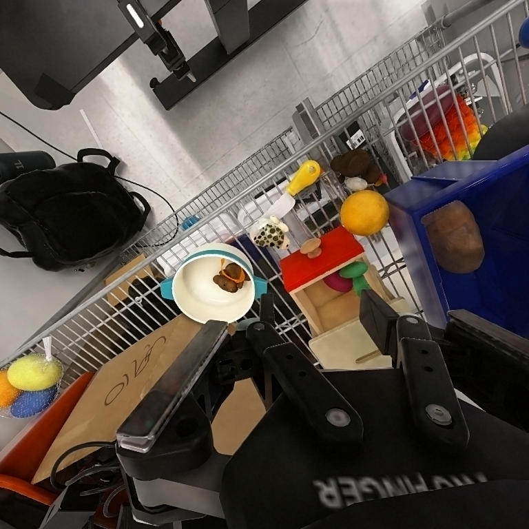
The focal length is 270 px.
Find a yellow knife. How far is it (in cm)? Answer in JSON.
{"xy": [299, 181], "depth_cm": 38.2}
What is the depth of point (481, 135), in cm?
38.0
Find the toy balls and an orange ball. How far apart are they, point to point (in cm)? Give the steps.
Toy balls: pixel (27, 396), depth ≈ 50.9 cm
Orange ball: pixel (357, 209), depth ≈ 36.4 cm
Gap in the image plane ≈ 66.4 cm
Depth gap = 50.9 - 36.4 = 14.5 cm
Straight-line distance = sqrt(gap in the image plane^2 + depth gap^2) = sqrt(66.4^2 + 14.5^2) = 68.0 cm
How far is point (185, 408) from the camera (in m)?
0.079
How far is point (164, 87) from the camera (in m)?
0.869
